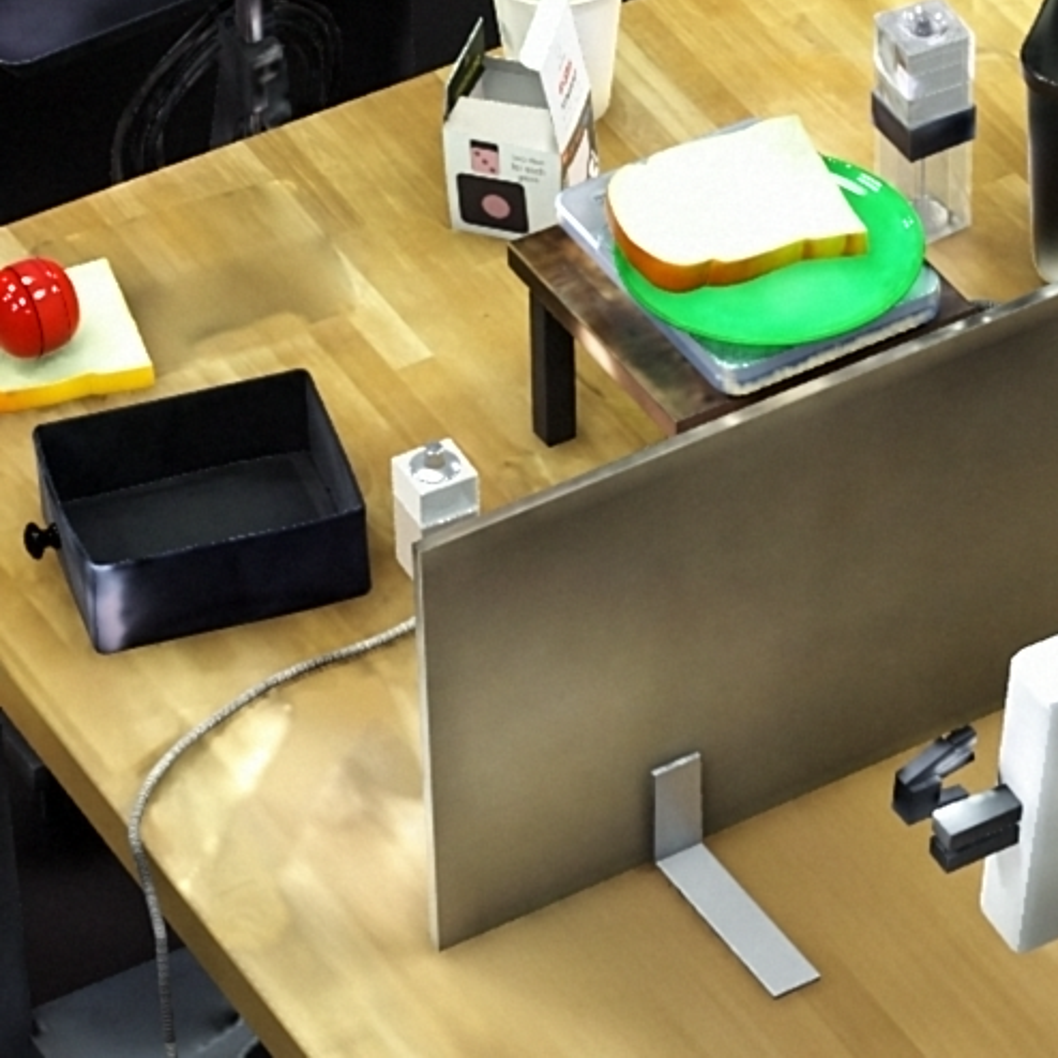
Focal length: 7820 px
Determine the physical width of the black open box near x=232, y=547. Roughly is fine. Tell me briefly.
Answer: I'd estimate 0.2m.
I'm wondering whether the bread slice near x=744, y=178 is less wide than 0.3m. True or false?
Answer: true
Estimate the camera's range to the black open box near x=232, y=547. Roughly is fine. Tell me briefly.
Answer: It's 4.4m away.
